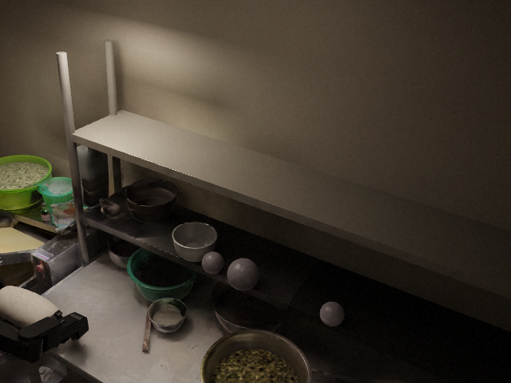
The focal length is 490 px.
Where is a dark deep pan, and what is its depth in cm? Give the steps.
Pixel: (144, 215)
Endpoints: (127, 200), (176, 200)
Span in the image = 176 - 127 = 49 px
Physical span ≈ 24.5 cm
Depth = focal length * physical span / span in the image = 490 * 24.5 / 49 = 245.0 cm
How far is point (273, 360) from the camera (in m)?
2.149
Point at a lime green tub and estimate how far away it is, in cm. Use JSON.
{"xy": [10, 198], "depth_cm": 270.7}
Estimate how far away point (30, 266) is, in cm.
272.6
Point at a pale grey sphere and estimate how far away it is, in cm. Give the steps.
Pixel: (243, 278)
Endpoints: (226, 274), (259, 274)
Span in the image = 259 - 226 = 33 px
Physical span ≈ 14.0 cm
Depth = focal length * physical span / span in the image = 490 * 14.0 / 33 = 207.9 cm
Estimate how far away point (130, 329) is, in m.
2.318
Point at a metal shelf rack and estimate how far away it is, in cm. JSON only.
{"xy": [355, 218], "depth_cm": 186.6}
